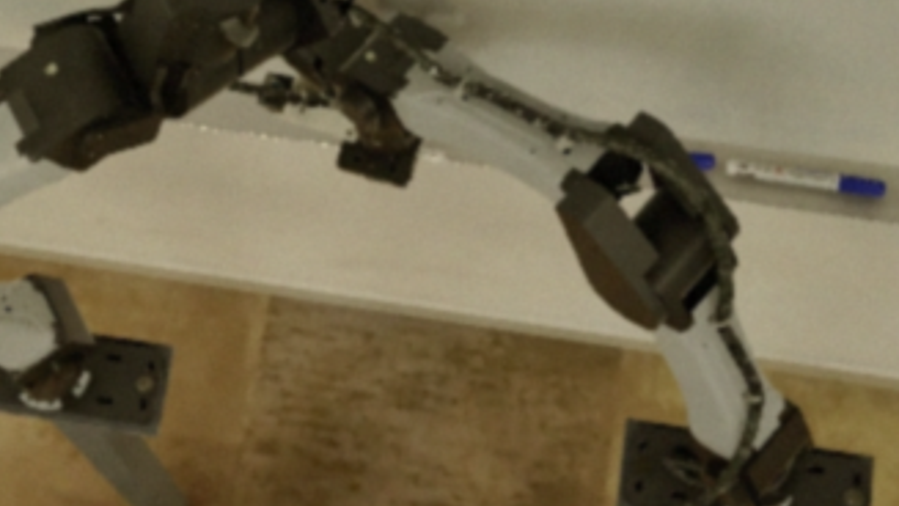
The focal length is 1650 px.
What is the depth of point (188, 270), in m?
2.343
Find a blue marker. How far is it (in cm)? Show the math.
Position in the image: (812, 182)
Endpoints: (725, 167), (849, 183)
Size in pixels = √((849 - 725)² + (183 - 167)²) = 125 px
Actual size ≈ 10.9 cm
Distance = focal length · actual size / size in pixels = 1650 · 10.9 / 125 = 143.9 cm
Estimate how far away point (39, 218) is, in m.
2.259
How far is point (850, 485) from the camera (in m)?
1.401
